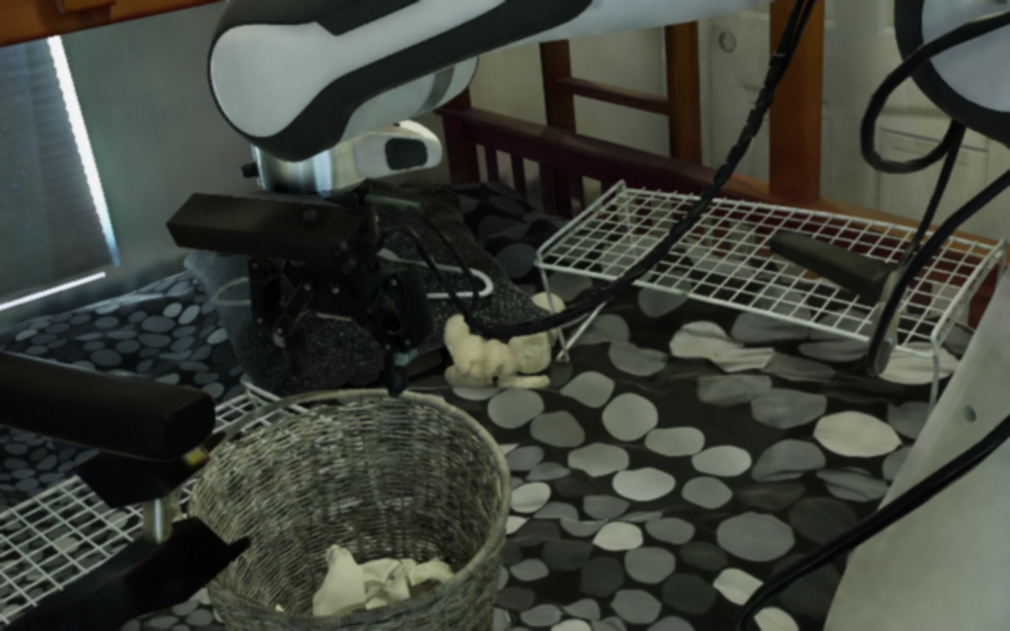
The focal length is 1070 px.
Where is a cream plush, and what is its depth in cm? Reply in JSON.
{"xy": [471, 364], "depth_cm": 153.9}
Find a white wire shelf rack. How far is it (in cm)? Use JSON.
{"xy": [99, 517], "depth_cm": 110.5}
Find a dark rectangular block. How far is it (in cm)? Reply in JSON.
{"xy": [868, 275], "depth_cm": 125.7}
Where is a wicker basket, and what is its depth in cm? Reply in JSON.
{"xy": [476, 597], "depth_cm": 86.6}
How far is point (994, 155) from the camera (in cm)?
229.3
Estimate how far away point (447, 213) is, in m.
1.921
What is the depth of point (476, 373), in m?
1.544
